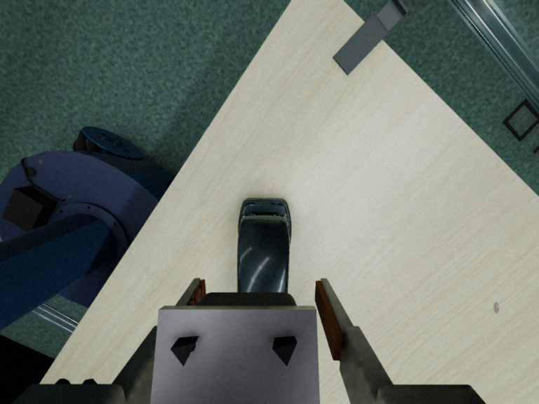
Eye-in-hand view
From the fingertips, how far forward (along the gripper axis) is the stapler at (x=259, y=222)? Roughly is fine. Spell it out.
Five centimetres
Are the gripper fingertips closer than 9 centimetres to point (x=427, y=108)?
No
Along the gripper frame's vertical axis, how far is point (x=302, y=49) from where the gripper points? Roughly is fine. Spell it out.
Seventeen centimetres up
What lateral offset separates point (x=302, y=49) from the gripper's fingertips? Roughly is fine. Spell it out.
Three centimetres to the right
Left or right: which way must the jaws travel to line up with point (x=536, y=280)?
Right
